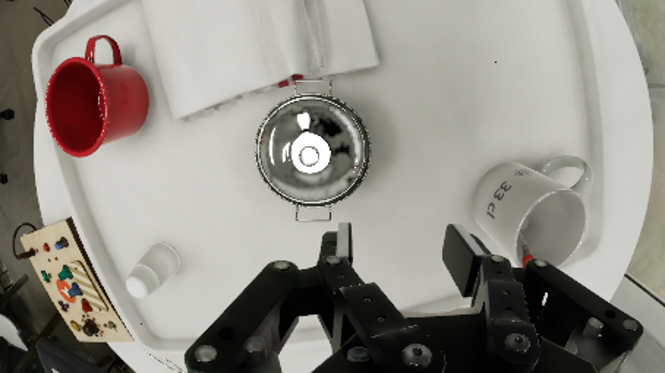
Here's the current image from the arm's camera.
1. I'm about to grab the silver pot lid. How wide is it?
0.093m.
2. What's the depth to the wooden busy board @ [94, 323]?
0.332m.
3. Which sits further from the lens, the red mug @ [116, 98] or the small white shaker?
The small white shaker.
